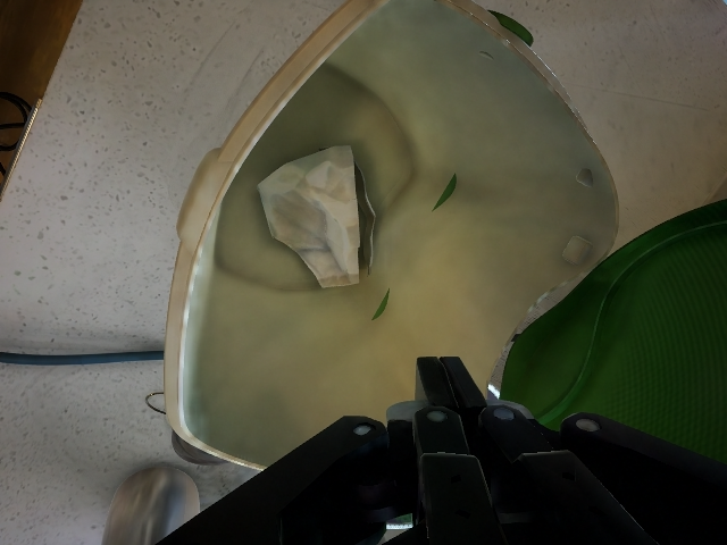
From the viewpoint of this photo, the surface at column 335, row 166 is 39 cm away.
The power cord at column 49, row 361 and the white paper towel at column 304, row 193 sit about 25 cm from each other.
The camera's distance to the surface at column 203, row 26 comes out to 37 cm.
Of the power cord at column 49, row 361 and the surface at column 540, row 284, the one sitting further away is the power cord at column 49, row 361.
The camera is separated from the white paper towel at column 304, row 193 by 39 cm.
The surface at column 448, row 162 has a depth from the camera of 40 cm.
